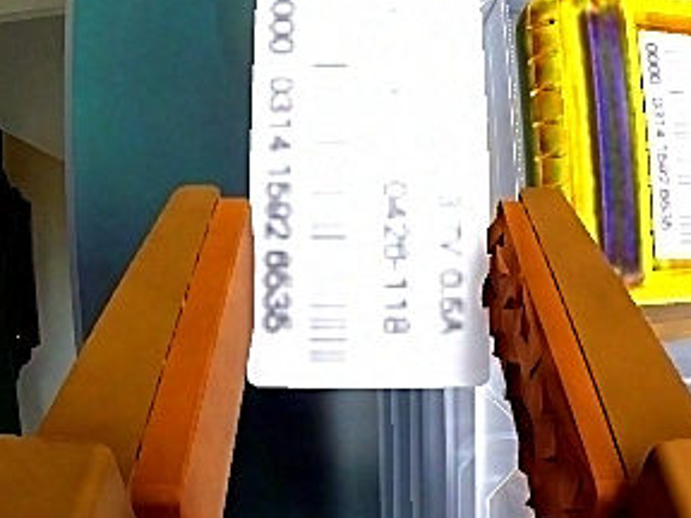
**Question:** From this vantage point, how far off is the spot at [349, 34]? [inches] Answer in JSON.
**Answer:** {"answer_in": 2.8}

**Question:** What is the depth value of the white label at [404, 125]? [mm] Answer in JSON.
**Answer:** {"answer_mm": 70}

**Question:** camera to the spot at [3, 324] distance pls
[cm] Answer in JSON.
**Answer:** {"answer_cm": 63.3}

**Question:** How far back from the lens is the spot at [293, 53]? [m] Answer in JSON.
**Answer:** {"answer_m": 0.071}

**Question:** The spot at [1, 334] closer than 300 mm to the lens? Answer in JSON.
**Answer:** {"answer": false}

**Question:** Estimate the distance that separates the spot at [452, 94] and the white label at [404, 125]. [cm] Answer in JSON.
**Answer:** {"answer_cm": 0.6}

